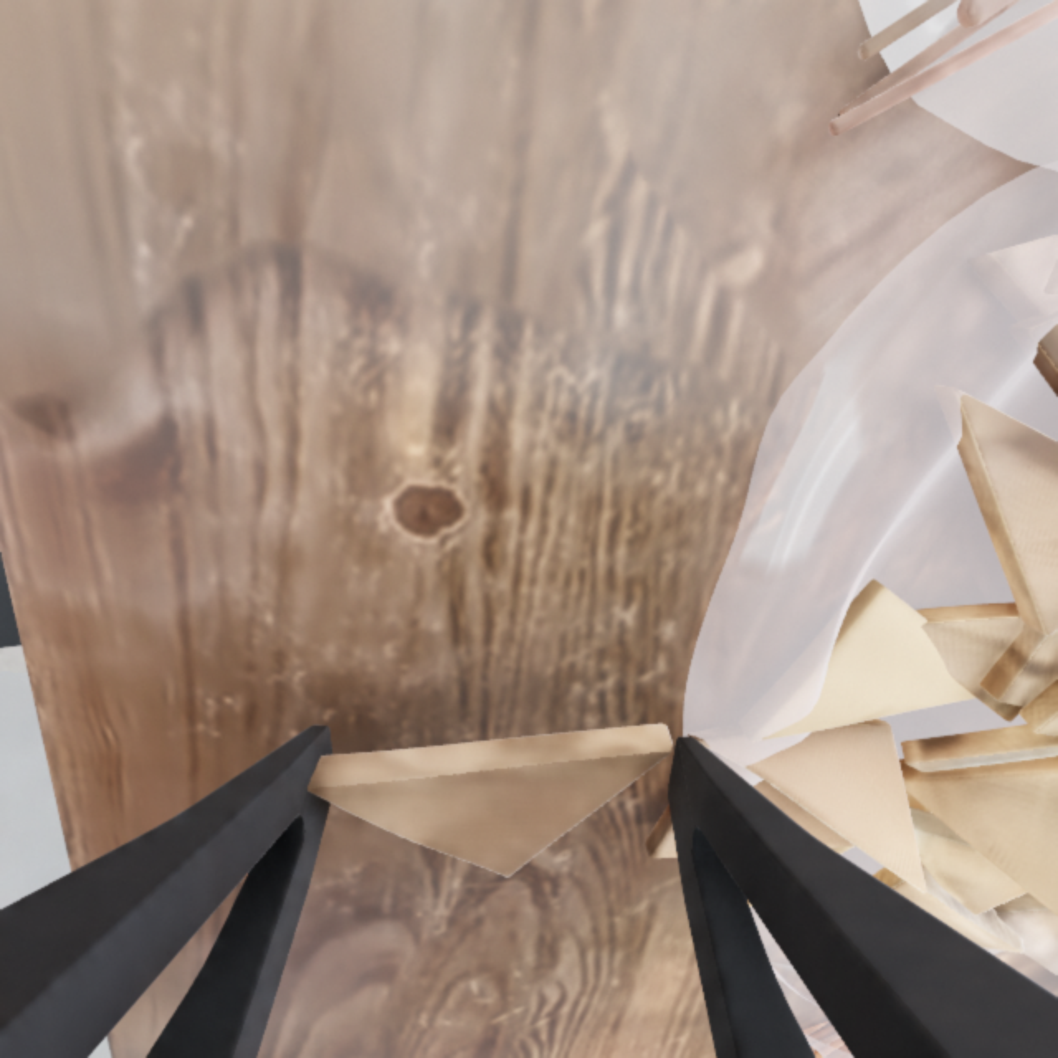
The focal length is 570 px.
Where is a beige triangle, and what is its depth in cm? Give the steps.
Position in the image: (867, 782)
Endpoints: (834, 831), (895, 745)
Apparent size = sqrt((895 - 834)^2 + (831 - 745)^2) = 105 px
Physical size: about 2.6 cm
Distance = focal length * physical size / apparent size = 570 * 2.6 / 105 = 14.1 cm
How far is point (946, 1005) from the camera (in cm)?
4.5
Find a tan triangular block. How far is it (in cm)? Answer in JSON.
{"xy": [417, 797], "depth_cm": 9.6}
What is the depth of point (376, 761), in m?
0.097
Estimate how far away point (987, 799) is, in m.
0.131
